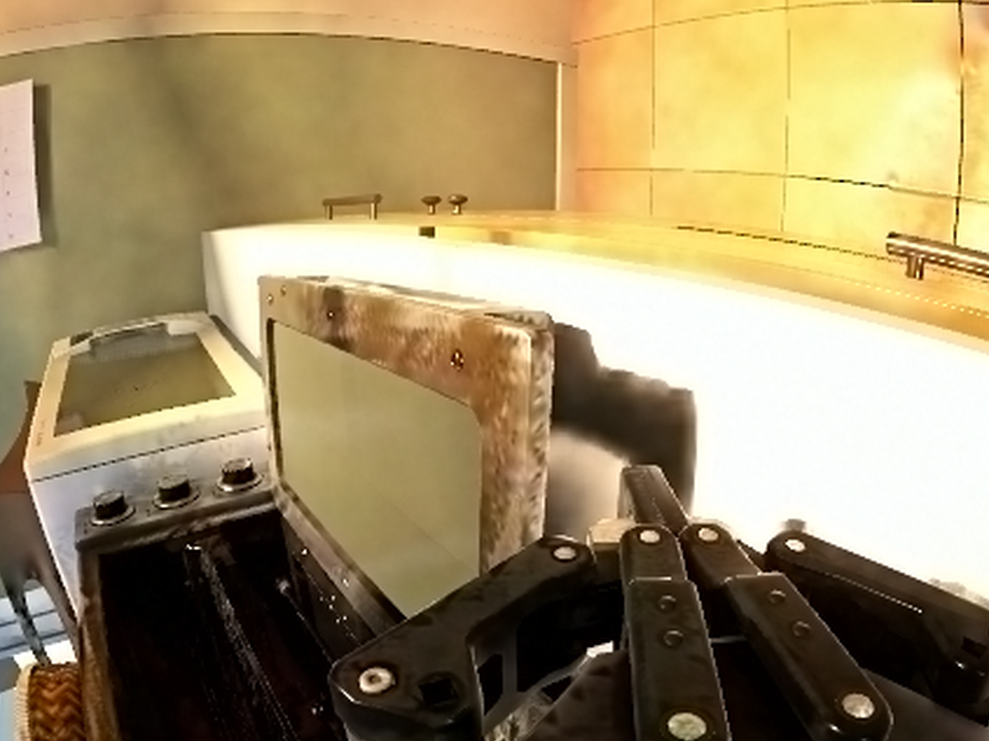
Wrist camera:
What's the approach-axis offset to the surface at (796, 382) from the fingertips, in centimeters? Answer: 2.4cm
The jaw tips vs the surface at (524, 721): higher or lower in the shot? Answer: higher
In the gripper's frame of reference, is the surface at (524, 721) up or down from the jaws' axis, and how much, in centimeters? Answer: 11.7cm down
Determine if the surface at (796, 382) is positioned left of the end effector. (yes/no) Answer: no
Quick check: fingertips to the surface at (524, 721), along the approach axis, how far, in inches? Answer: 1.1in
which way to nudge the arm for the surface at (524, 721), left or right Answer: left
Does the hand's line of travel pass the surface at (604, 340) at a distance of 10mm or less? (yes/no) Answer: no
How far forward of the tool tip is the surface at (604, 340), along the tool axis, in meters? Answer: 0.096m
